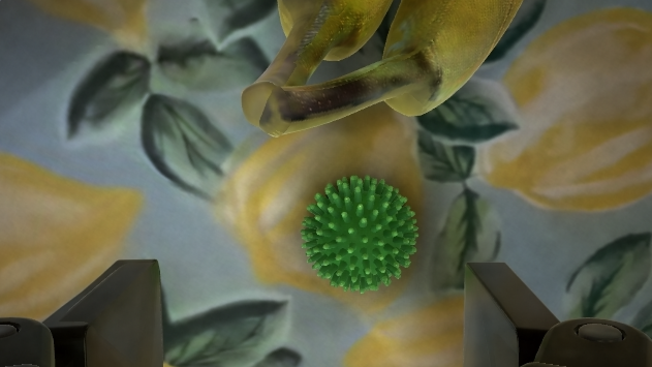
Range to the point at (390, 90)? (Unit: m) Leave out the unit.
0.188

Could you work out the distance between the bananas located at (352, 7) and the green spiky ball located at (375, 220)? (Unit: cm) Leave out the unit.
6.5

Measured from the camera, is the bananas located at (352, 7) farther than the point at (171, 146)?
no

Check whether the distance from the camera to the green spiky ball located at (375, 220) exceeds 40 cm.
no

